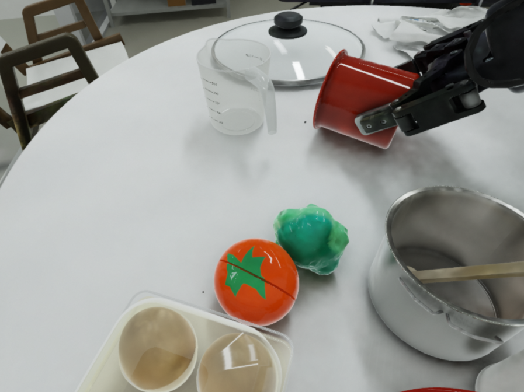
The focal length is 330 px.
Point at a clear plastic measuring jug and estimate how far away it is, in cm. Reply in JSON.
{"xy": [231, 88], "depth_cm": 34.3}
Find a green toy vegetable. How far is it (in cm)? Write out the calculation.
Pixel: (298, 234)
Edges: (282, 210), (339, 263)
Size in the image = √((339 − 282)² + (263 − 210)²) = 78 px
Physical size ≈ 5.7 cm
Distance from the camera = focal length × physical size ÷ size in the image = 330 × 5.7 ÷ 78 = 24.1 cm
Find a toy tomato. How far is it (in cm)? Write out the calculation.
Pixel: (242, 275)
Edges: (216, 266), (297, 293)
Size in the image = √((297 − 216)² + (293 − 266)²) = 85 px
Physical size ≈ 5.7 cm
Distance from the camera = focal length × physical size ÷ size in the image = 330 × 5.7 ÷ 85 = 22.1 cm
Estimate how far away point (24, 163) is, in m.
0.381
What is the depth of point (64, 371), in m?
0.220
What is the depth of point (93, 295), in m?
0.258
